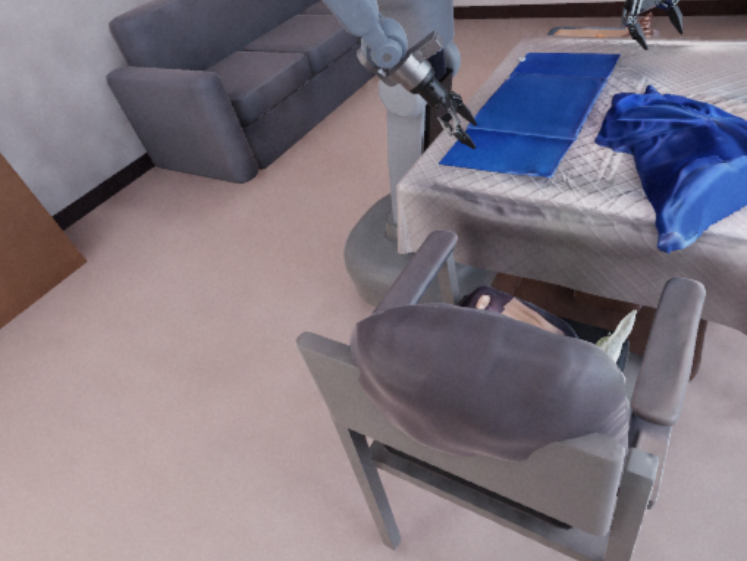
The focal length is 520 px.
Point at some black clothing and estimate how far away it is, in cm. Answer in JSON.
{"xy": [496, 300], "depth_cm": 109.4}
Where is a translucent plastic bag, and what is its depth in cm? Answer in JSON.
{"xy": [609, 344], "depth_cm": 103.8}
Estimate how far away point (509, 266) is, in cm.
130.0
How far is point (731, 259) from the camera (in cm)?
98.1
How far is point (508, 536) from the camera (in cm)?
133.6
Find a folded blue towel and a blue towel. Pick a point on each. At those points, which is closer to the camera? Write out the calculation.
Folded blue towel: pixel (521, 99), depth ≈ 148.9 cm
Blue towel: pixel (530, 159), depth ≈ 128.0 cm
Compare the depths: 128.0 < 148.9
Closer: blue towel
